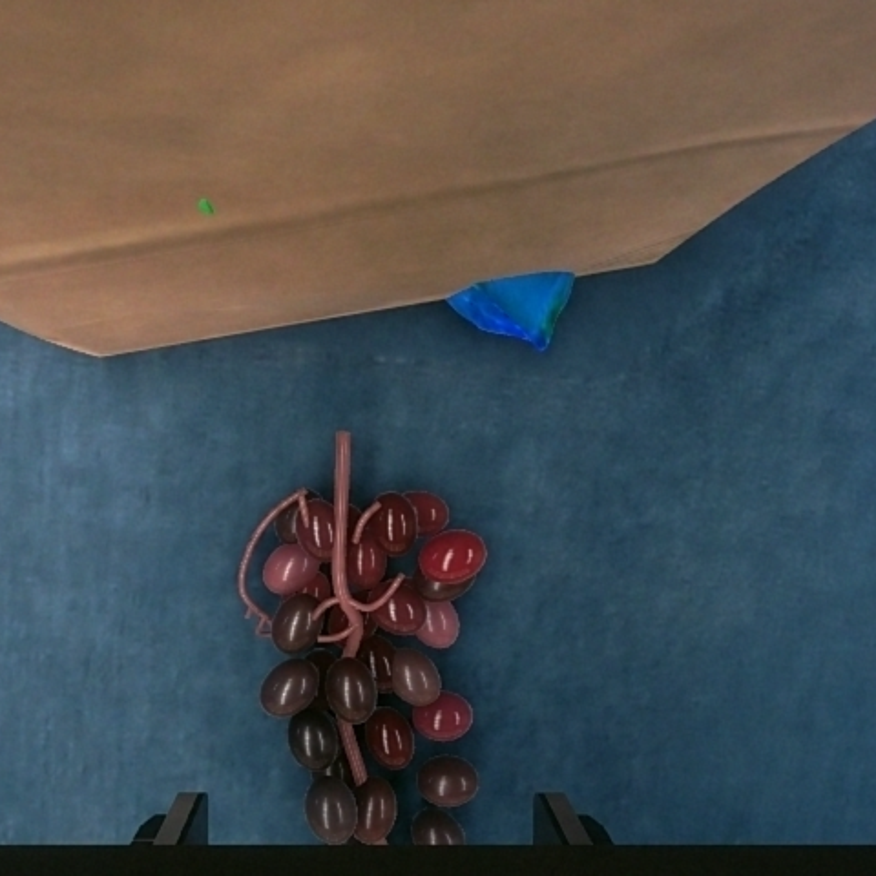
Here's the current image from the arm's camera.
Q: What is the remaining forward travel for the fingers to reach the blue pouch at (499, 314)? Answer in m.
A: 0.067
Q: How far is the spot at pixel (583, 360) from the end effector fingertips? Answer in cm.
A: 17.1
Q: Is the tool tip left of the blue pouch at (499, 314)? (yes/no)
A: Yes
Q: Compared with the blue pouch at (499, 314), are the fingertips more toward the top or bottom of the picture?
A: Bottom
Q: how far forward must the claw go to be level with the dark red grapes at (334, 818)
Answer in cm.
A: 4.3
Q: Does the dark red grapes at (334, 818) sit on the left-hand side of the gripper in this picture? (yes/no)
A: Yes
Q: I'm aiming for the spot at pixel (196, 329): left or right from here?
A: left
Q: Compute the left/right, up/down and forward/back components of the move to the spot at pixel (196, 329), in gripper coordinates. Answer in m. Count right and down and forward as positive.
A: [-0.059, -0.133, 0.069]
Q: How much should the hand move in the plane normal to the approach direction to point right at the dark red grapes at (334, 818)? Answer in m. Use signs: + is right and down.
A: [-0.011, 0.023]
